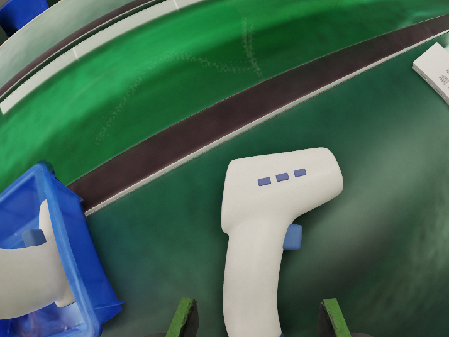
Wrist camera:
Operator: hmm, the point at <320, 174>... left of my hand or right?
Robot: Right.
Operator: How far is the thermometer at <262, 180> laterally from where the fingertips are?
Robot: About 0.3 cm right, I think.
Operator: fingers to the point at <210, 77> how far
Robot: Something like 25.7 cm.
Operator: Measured only along the gripper's pointing direction, how far away from the fingertips is the thermometer at <262, 180>?
Robot: Estimated 4.9 cm.
Operator: Up or down in the image to point at the thermometer at <262, 180>?
Robot: Up.
